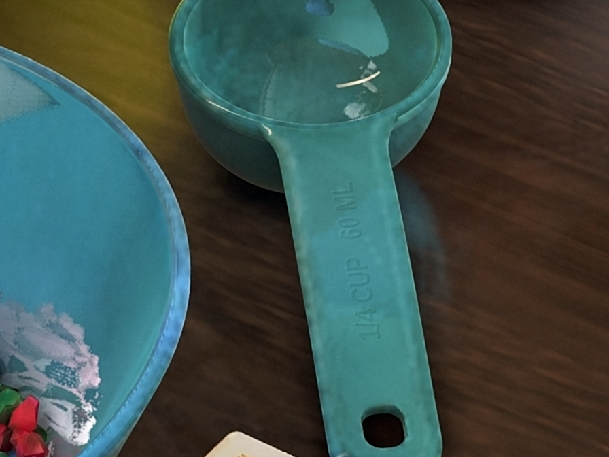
Identify whichever of pixel (364, 10) and pixel (132, 247) lies farther from the camera.
(A) pixel (364, 10)
(B) pixel (132, 247)
-> (A) pixel (364, 10)
In the actual world, the blue scoop at (359, 54) is how far from pixel (602, 447)?
(A) 7.6 inches
(B) 5.1 inches
-> (B) 5.1 inches
Would you say pixel (602, 447) or pixel (513, 37) is farther from the camera?
(A) pixel (602, 447)
(B) pixel (513, 37)
-> (B) pixel (513, 37)
Tell me the distance from the viewpoint to the blue scoop at (359, 54).
(A) 71.6 inches
(B) 39.2 inches
(C) 21.4 inches
-> (C) 21.4 inches
Depth to pixel (374, 428), please.
(A) 35.1 inches
(B) 18.1 inches
(C) 67.9 inches
-> (B) 18.1 inches
Along the viewing direction, how far away is pixel (235, 200)?
(A) 20.6 inches
(B) 37.6 inches
-> (A) 20.6 inches
